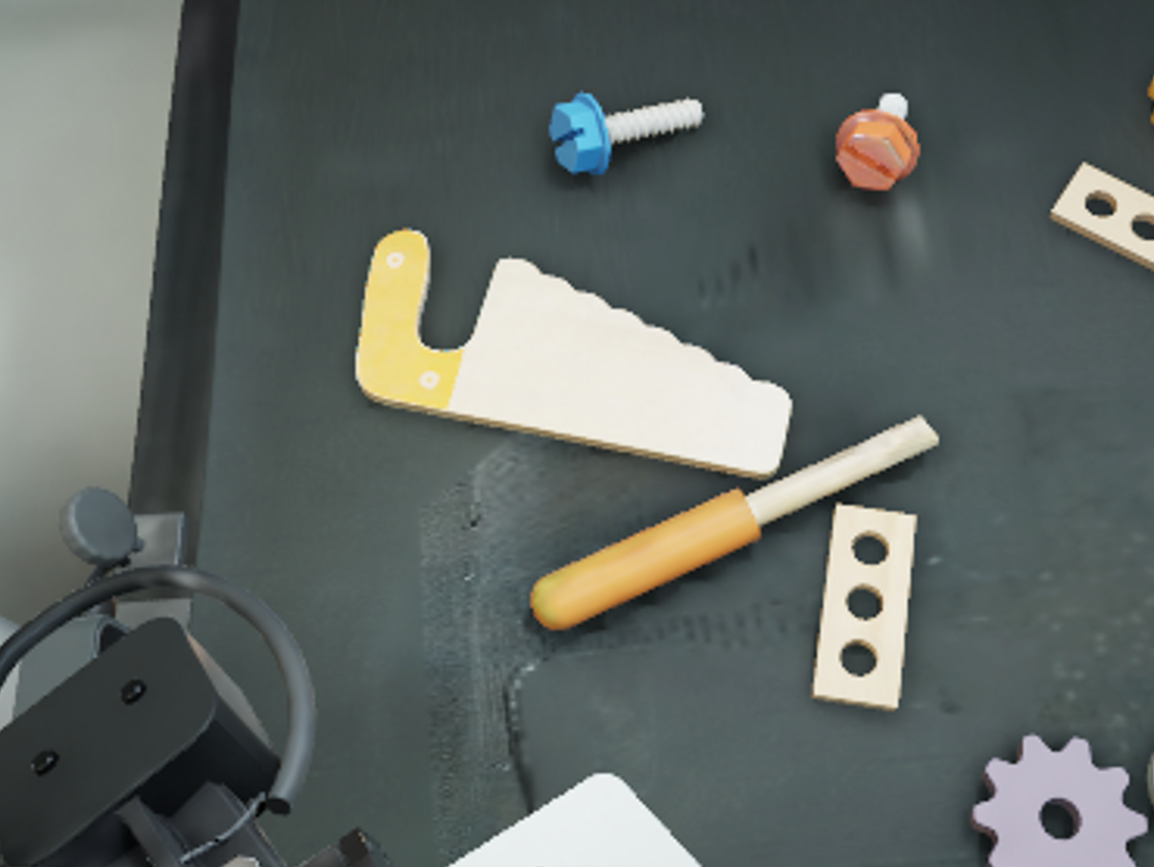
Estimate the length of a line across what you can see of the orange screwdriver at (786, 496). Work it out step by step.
True size ~ 15.7 cm
Endpoints: (533, 612), (932, 430)
Size in the image = sqrt((932 - 533)**2 + (612 - 430)**2) = 439 px
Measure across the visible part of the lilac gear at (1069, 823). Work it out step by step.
True size ~ 5.6 cm
Endpoints: (970, 817), (1147, 829)
Size in the image = sqrt((1147 - 970)**2 + (829 - 817)**2) = 177 px
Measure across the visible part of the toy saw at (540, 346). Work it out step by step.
True size ~ 16.6 cm
Endpoints: (365, 311), (785, 395)
Size in the image = sqrt((785 - 365)**2 + (395 - 311)**2) = 428 px
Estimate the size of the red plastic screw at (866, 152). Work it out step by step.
True size ~ 3.1 cm
Endpoints: (842, 168), (910, 127)
Size in the image = sqrt((910 - 842)**2 + (168 - 127)**2) = 79 px
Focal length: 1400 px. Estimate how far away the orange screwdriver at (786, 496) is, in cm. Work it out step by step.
Depth = focal length * true size / size in the image = 1400 * 15.7 / 439 = 50.1 cm
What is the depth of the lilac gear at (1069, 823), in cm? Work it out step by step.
Depth = focal length * true size / size in the image = 1400 * 5.6 / 177 = 44.3 cm
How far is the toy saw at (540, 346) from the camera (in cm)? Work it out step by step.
Depth = focal length * true size / size in the image = 1400 * 16.6 / 428 = 54.3 cm
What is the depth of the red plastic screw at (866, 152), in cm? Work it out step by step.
Depth = focal length * true size / size in the image = 1400 * 3.1 / 79 = 54.9 cm
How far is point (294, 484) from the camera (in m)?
0.52
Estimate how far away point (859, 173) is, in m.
0.56
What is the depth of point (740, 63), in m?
0.61
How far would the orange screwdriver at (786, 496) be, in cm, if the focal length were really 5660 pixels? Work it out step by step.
Depth = focal length * true size / size in the image = 5660 * 15.7 / 439 = 202.4 cm
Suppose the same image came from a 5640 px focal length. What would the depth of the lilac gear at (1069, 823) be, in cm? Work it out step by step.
Depth = focal length * true size / size in the image = 5640 * 5.6 / 177 = 178.4 cm
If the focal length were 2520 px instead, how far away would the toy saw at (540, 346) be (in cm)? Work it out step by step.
Depth = focal length * true size / size in the image = 2520 * 16.6 / 428 = 97.7 cm
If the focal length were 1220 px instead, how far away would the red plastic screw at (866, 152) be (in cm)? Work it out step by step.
Depth = focal length * true size / size in the image = 1220 * 3.1 / 79 = 47.9 cm
